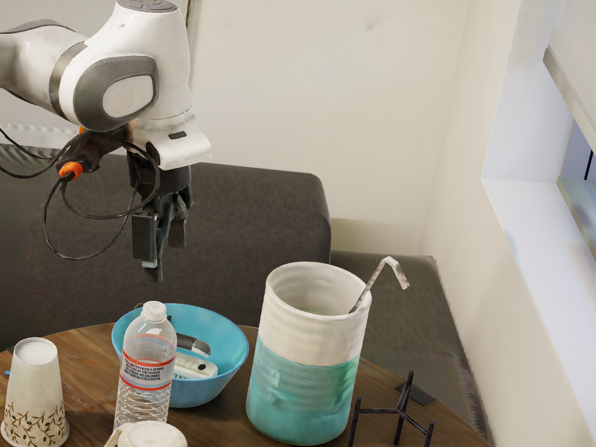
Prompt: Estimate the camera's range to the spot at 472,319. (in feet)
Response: 11

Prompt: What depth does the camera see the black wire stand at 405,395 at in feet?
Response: 7

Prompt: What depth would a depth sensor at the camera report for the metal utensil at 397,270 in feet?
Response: 7

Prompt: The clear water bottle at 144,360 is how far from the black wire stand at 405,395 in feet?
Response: 1

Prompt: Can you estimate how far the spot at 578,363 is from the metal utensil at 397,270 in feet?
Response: 3

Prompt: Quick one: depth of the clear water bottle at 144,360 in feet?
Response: 7

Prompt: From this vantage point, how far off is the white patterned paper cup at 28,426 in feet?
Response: 7

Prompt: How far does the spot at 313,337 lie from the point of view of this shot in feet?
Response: 7

